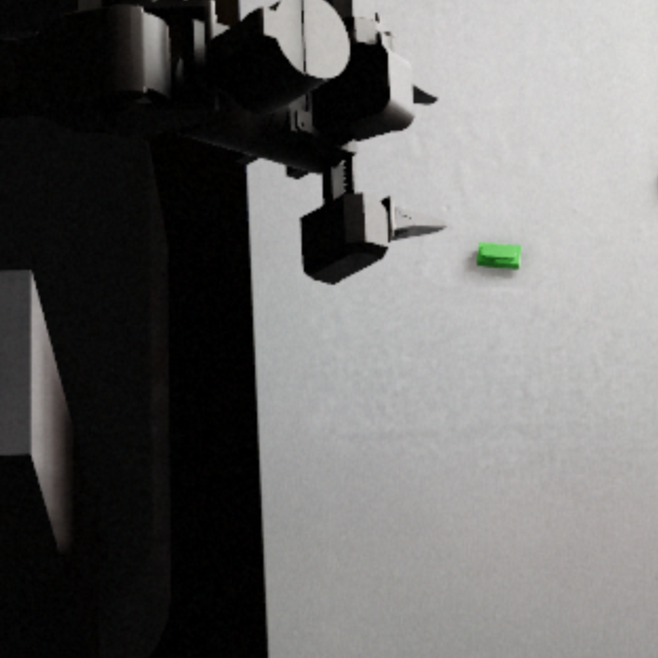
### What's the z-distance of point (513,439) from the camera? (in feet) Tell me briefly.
Close to 11.2 feet.

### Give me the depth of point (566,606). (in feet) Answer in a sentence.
That's 11.0 feet.

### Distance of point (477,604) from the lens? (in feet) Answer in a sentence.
That's 11.0 feet.

